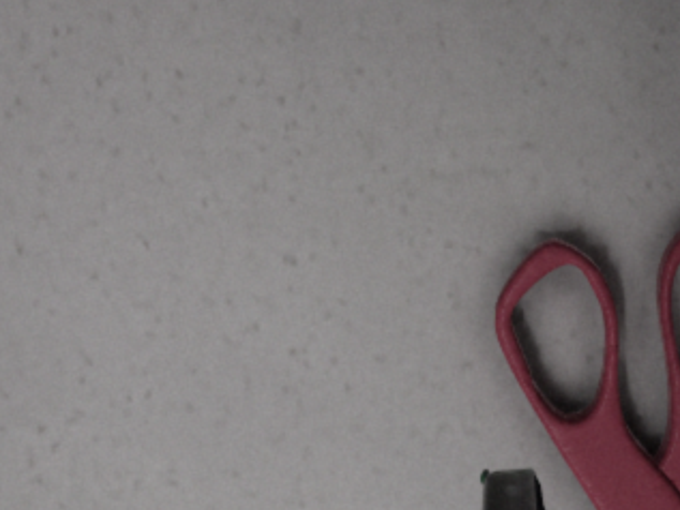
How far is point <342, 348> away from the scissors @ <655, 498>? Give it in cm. 9
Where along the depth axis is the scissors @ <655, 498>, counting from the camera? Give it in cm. 26
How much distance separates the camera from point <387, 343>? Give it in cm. 27
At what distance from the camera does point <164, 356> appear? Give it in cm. 28
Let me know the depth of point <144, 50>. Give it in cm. 26
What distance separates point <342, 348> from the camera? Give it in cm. 27
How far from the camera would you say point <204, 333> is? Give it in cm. 28
